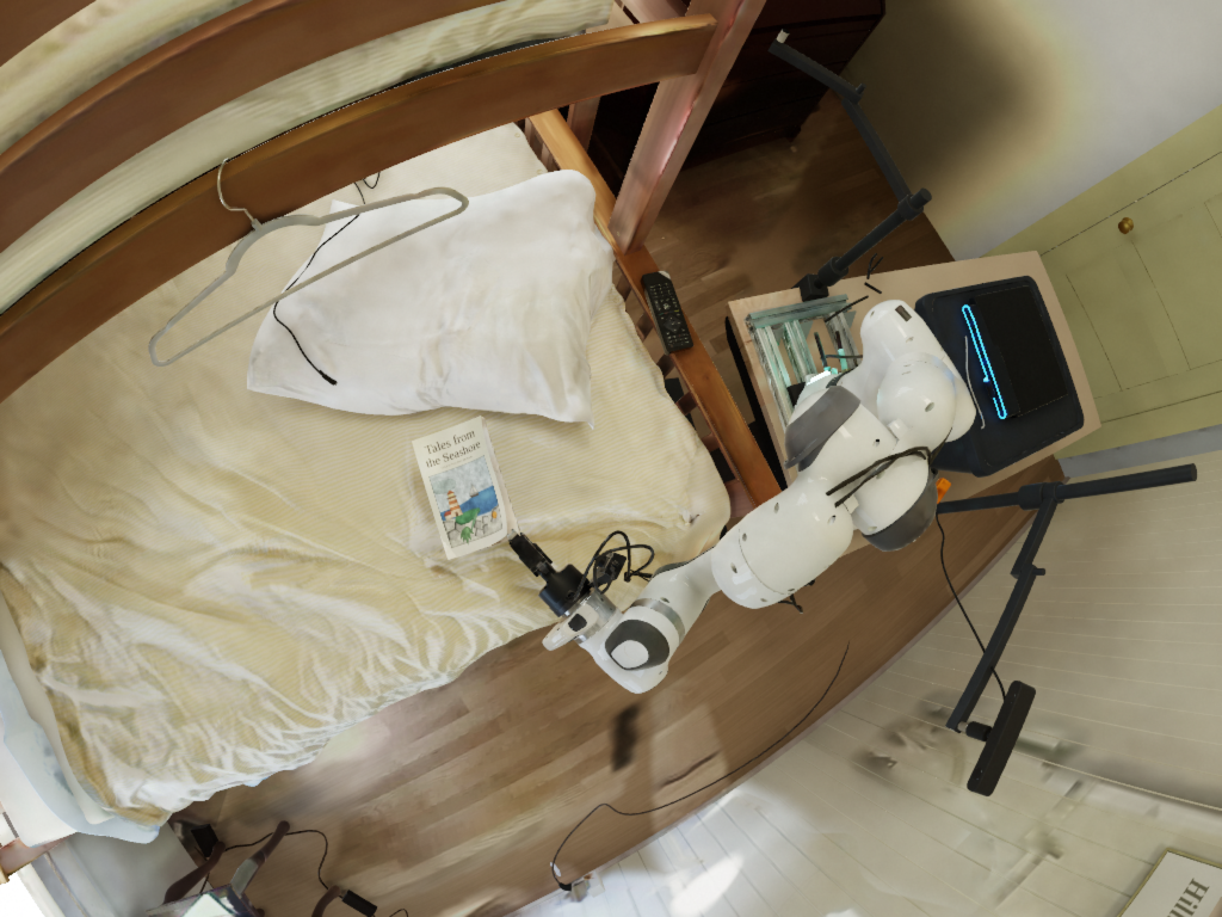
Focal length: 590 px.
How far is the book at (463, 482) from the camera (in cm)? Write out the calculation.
Actual span: about 20.0 cm
Endpoints: (447, 428), (484, 548)
Span in the image = sqrt((484 - 447)^2 + (548 - 428)^2) = 126 px
Distance from the camera = focal length * actual span / span in the image = 590 * 20.0 / 126 = 93.7 cm
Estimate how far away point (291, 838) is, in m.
1.558
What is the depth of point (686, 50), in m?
0.569
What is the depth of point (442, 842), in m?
1.662
